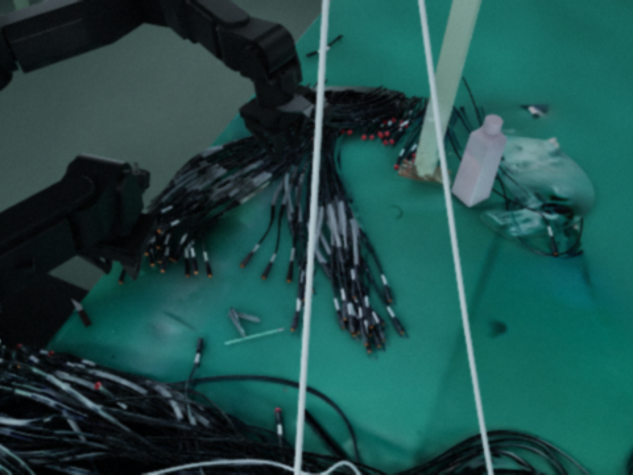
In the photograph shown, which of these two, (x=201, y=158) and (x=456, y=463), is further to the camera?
(x=201, y=158)

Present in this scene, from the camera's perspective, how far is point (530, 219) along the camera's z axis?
4.289 feet

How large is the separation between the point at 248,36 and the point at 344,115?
17.40 inches

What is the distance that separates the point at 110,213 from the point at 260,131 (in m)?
0.310

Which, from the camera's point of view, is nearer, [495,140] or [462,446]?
[462,446]

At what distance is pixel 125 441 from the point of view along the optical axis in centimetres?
94.2

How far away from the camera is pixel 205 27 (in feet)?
3.516

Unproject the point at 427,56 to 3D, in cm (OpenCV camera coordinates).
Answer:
(6.7, -10.9, 42.8)

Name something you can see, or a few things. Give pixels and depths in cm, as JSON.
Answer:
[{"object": "cable connectors", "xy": [289, 275], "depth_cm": 118.0}, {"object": "black cables", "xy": [384, 132], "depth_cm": 143.2}, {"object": "clear plastic bag", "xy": [566, 182], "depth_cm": 137.9}, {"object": "pink plastic bottle", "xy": [480, 143], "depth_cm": 123.0}]

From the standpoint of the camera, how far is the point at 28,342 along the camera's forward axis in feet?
5.407

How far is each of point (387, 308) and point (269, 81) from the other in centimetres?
40.9

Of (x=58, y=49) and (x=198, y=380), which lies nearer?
(x=198, y=380)

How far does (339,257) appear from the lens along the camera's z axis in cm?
120.9

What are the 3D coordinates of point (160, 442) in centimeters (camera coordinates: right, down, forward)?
(-20.6, 27.0, 93.3)

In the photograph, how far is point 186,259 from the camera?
46.55 inches

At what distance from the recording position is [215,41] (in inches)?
41.92

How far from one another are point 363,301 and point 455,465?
28.9 cm

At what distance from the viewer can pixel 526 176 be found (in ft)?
4.535
